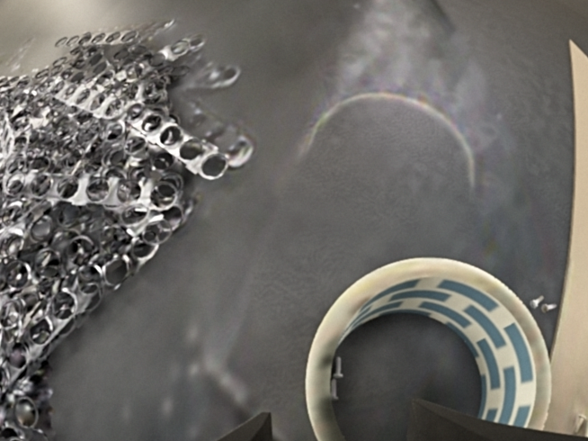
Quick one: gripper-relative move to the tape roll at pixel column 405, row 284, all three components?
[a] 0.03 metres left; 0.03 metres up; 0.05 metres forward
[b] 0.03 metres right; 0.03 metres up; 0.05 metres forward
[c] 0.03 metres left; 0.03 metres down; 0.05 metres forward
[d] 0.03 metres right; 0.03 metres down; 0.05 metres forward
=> [b] 0.03 metres right; 0.03 metres up; 0.05 metres forward
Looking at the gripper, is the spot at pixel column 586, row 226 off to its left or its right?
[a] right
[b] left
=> [a] right
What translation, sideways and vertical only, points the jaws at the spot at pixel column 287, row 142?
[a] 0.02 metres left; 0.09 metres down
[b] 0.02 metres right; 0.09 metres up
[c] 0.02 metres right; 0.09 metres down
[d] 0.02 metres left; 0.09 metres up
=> [d] 0.02 metres left; 0.09 metres up
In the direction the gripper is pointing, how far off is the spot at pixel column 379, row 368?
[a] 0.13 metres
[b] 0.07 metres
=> [b] 0.07 metres
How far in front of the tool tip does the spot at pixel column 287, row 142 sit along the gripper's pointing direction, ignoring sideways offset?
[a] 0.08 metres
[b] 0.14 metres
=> [b] 0.14 metres
